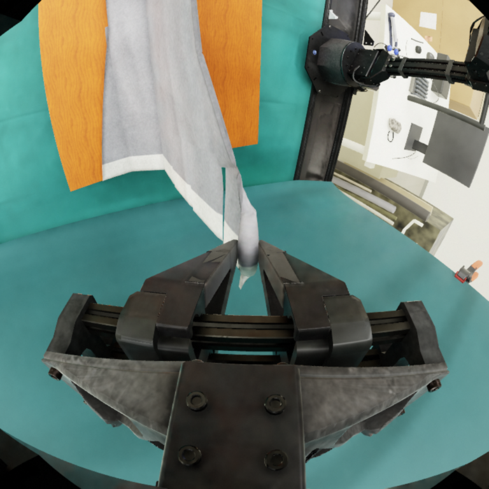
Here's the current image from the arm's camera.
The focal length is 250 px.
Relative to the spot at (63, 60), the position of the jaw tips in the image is lower.
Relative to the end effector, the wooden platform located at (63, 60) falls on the left.
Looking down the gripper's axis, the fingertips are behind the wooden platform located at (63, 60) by 7.3 in.
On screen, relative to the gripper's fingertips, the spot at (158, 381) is lower.
